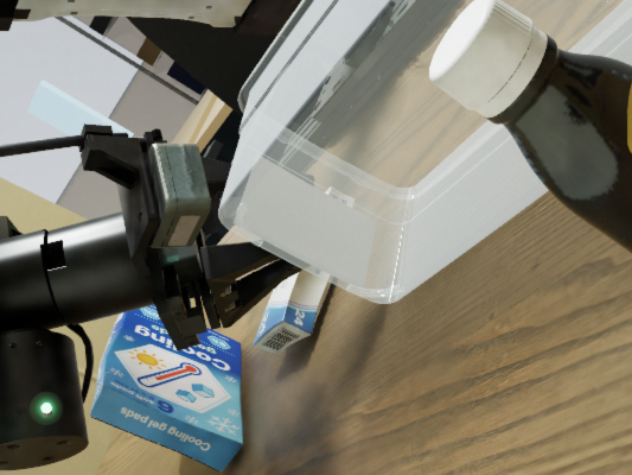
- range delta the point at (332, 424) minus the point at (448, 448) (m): 0.126
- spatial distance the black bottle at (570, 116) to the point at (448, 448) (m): 0.174
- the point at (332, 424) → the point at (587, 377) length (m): 0.212
